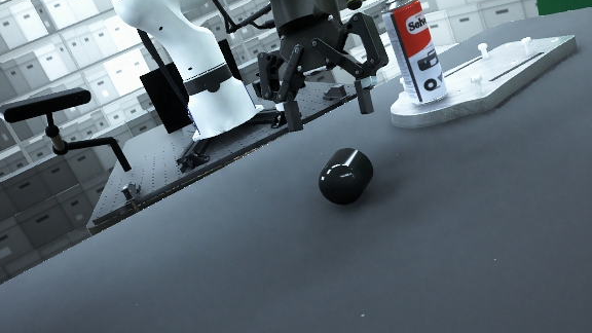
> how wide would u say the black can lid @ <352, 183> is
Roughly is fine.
5cm
